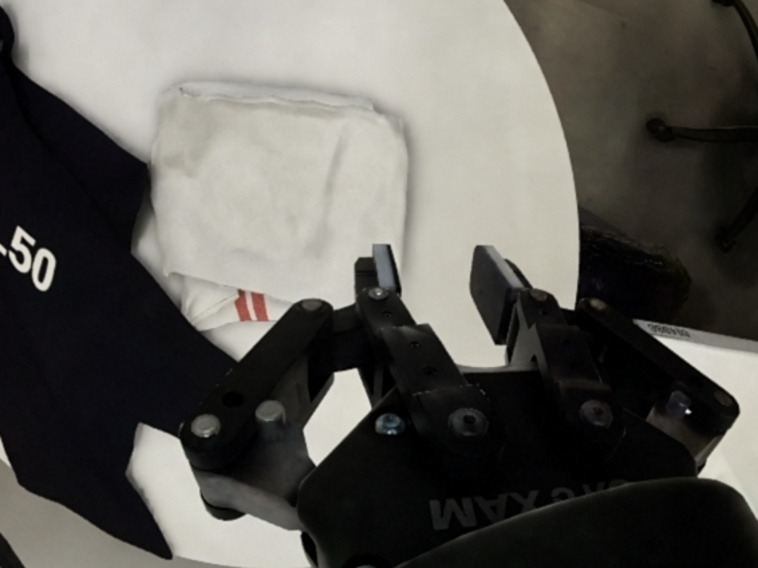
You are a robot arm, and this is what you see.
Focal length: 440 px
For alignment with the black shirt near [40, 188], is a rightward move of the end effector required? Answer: No
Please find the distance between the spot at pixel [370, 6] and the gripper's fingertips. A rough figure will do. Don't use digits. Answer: Seventeen centimetres
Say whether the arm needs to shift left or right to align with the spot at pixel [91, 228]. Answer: Left
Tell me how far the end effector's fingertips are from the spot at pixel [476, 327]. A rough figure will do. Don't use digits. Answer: Seventeen centimetres
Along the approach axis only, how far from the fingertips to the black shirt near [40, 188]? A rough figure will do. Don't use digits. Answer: Fifteen centimetres
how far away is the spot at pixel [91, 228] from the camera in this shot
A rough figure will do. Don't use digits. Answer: Thirty-one centimetres
